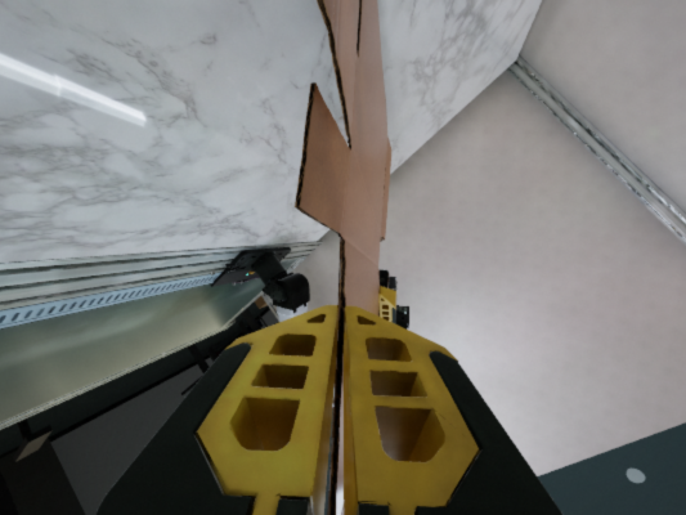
**Question:** Calculate the distance from the spot at pixel (250,350) to the spot at pixel (485,224).
A) 1.610 m B) 0.855 m C) 0.453 m
**Answer:** B)

**Question:** As seen in the photo, which lies farther from the camera: the spot at pixel (13,148) or the spot at pixel (485,224)?
A) the spot at pixel (13,148) B) the spot at pixel (485,224)
**Answer:** B)

**Question:** From the camera, how far is the spot at pixel (58,9)?
A) 0.094 m B) 0.147 m C) 0.039 m D) 0.060 m
**Answer:** B)

**Question:** Find the depth of the spot at pixel (250,350).
A) 0.064 m B) 0.034 m
**Answer:** A)

**Question:** Can you measure the spot at pixel (213,3) to the spot at pixel (592,345)?
A) 1.478 m B) 1.016 m
**Answer:** B)

**Question:** Which one's nearer, the spot at pixel (592,345) or the spot at pixel (213,3)?
A) the spot at pixel (592,345) B) the spot at pixel (213,3)
**Answer:** B)

